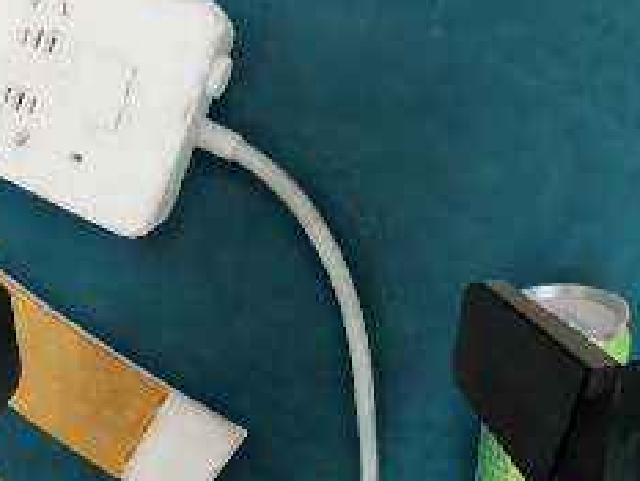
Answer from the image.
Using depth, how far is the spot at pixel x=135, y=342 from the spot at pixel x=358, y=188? 4.7 in
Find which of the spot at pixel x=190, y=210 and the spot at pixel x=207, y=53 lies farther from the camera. the spot at pixel x=190, y=210
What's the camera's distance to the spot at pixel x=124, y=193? 6.5 in
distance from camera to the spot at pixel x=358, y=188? 7.5 in
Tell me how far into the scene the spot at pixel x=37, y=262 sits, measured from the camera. 8.0 in
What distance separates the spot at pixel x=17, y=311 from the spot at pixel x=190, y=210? 4.0 in
